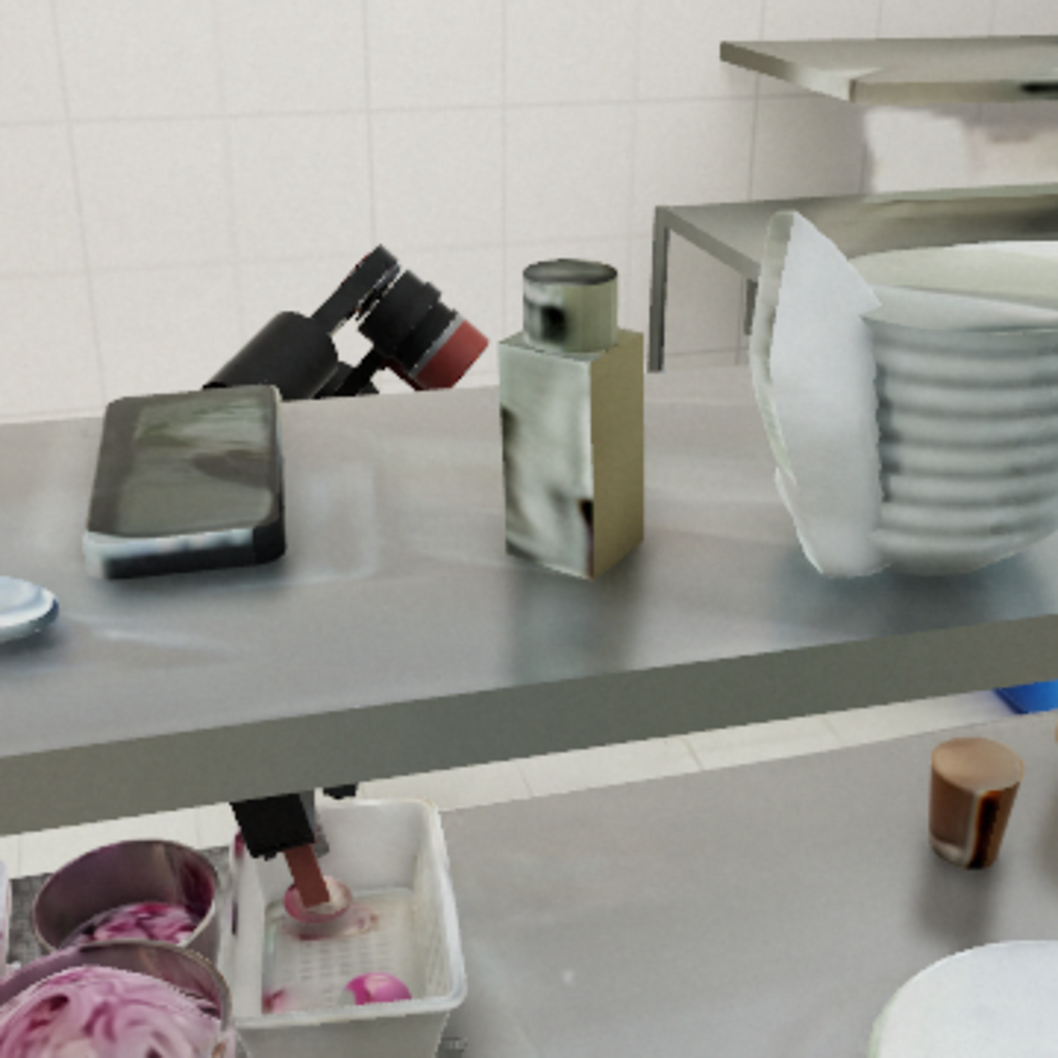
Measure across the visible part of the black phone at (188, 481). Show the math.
Actual size ~ 7.9 cm
Opposite edges: (91, 491), (285, 473)
Size in pixels = sqrt((285 - 91)**2 + (491 - 473)**2) = 195 px
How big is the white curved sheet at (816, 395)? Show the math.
Actual size ~ 13.0 cm
Opposite edges: (811, 223), (823, 575)
Size in pixels = sqrt((823 - 811)**2 + (575 - 223)**2) = 352 px
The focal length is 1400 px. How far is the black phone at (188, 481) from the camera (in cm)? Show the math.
Distance = focal length * actual size / size in pixels = 1400 * 7.9 / 195 = 56.7 cm
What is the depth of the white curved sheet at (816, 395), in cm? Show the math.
Distance = focal length * actual size / size in pixels = 1400 * 13.0 / 352 = 51.7 cm
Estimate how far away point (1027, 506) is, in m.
0.510
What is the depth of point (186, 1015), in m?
0.790
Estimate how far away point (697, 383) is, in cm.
74.7
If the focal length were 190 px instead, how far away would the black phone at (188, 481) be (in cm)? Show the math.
Distance = focal length * actual size / size in pixels = 190 * 7.9 / 195 = 7.7 cm
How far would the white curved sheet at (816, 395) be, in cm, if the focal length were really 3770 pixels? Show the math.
Distance = focal length * actual size / size in pixels = 3770 * 13.0 / 352 = 139.2 cm
